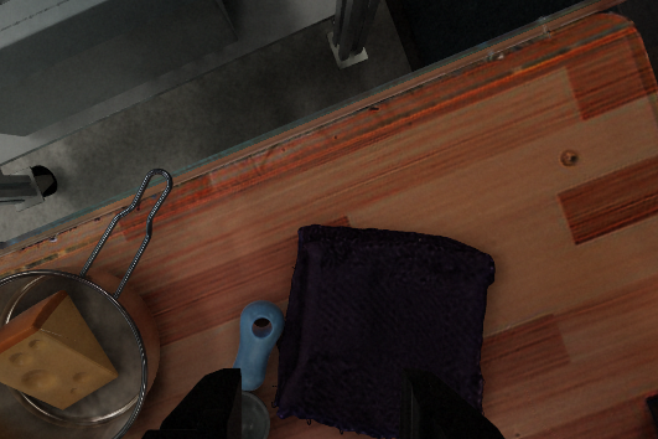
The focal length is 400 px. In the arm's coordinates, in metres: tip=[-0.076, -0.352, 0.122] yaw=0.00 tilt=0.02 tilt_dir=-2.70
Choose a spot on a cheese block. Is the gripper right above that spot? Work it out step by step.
Cheese block: pixel (45, 366)
Where the gripper would land: (320, 319)
Error right in the picture ≈ -0.140 m
Error up in the picture ≈ -0.023 m
Picture right, in the arm's axes = (cos(yaw), sin(yaw)) = (cos(0.00), sin(0.00)) = (1.000, 0.000)
Picture up, in the arm's axes = (-sin(yaw), cos(yaw)) = (0.000, 1.000)
Move = error right × picture right + error up × picture up = -0.140 × (1.000, 0.000) + (-0.023) × (0.000, 1.000) = (-0.140, -0.023) m
New position = tip + move = (-0.076, -0.352) + (-0.140, -0.023) = (-0.216, -0.375) m
Length of the move = √((-0.140)² + (-0.023)²) = 0.142 m
Lined up (within 0.02 m)? 0.142 ≥ 0.02, so no
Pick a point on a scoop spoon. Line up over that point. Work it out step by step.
Scoop spoon: pixel (259, 351)
Where the gripper would land: (320, 319)
Error right in the picture ≈ -0.032 m
Error up in the picture ≈ -0.016 m
Picture right, in the arm's axes = (cos(yaw), sin(yaw)) = (cos(0.00), sin(0.00)) = (1.000, 0.000)
Picture up, in the arm's axes = (-sin(yaw), cos(yaw)) = (0.000, 1.000)
Move = error right × picture right + error up × picture up = -0.032 × (1.000, 0.000) + (-0.016) × (0.000, 1.000) = (-0.032, -0.016) m
New position = tip + move = (-0.076, -0.352) + (-0.032, -0.016) = (-0.108, -0.368) m
Length of the move = √((-0.032)² + (-0.016)²) = 0.036 m
Lined up to begin with (within 0.02 m)? 0.036 ≥ 0.02, so no
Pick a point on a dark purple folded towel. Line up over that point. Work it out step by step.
Dark purple folded towel: pixel (387, 310)
Where the gripper would land: (320, 319)
Error right in the picture ≈ 0.034 m
Error up in the picture ≈ 0.003 m
Picture right, in the arm's axes = (cos(yaw), sin(yaw)) = (cos(0.00), sin(0.00)) = (1.000, 0.000)
Picture up, in the arm's axes = (-sin(yaw), cos(yaw)) = (0.000, 1.000)
Move = error right × picture right + error up × picture up = 0.034 × (1.000, 0.000) + 0.003 × (0.000, 1.000) = (0.034, 0.003) m
New position = tip + move = (-0.076, -0.352) + (0.034, 0.003) = (-0.042, -0.349) m
Length of the move = √(0.034² + 0.003²) = 0.034 m
Lined up to begin with (within 0.02 m)? 0.034 ≥ 0.02, so no
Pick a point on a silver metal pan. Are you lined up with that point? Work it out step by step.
Silver metal pan: pixel (125, 337)
Where the gripper would land: (320, 319)
Error right in the picture ≈ -0.109 m
Error up in the picture ≈ -0.017 m
Picture right, in the arm's axes = (cos(yaw), sin(yaw)) = (cos(0.00), sin(0.00)) = (1.000, 0.000)
Picture up, in the arm's axes = (-sin(yaw), cos(yaw)) = (0.000, 1.000)
Move = error right × picture right + error up × picture up = -0.109 × (1.000, 0.000) + (-0.017) × (0.000, 1.000) = (-0.109, -0.017) m
New position = tip + move = (-0.076, -0.352) + (-0.109, -0.017) = (-0.185, -0.369) m
Length of the move = √((-0.109)² + (-0.017)²) = 0.110 m
Lined up (within 0.02 m)? 0.110 ≥ 0.02, so no
